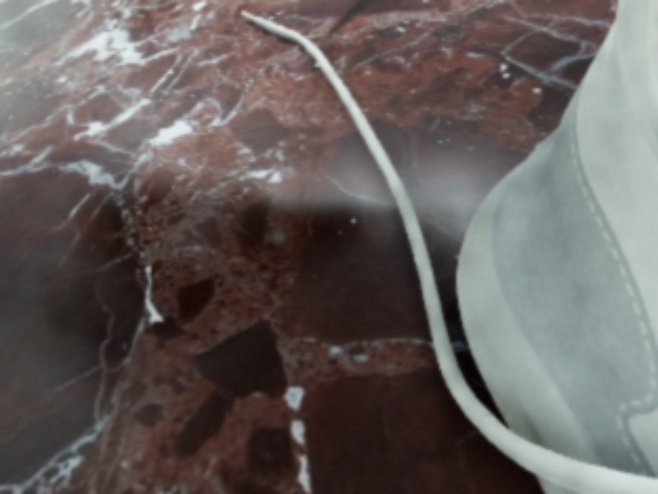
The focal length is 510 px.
distance camera pixel (110, 51)
312 millimetres

So how far away from us is pixel (541, 383) in this picture?
100 millimetres

Straight-line distance, pixel (394, 360) to pixel (583, 165)?
82 millimetres

Identify the one closer to the camera: pixel (583, 165) or pixel (394, 360).
pixel (583, 165)

